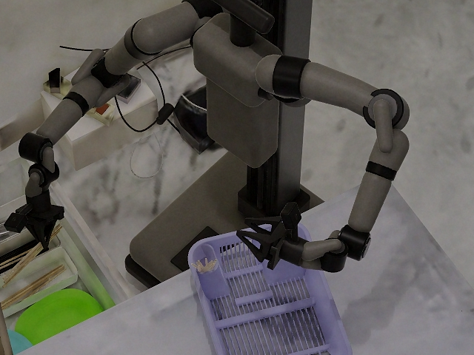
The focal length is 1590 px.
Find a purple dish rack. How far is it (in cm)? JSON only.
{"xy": [314, 282], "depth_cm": 351.8}
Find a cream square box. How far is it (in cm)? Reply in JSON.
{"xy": [109, 116], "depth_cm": 452.0}
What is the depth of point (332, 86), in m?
3.350
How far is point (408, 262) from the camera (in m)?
3.590
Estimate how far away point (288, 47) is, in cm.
364.7
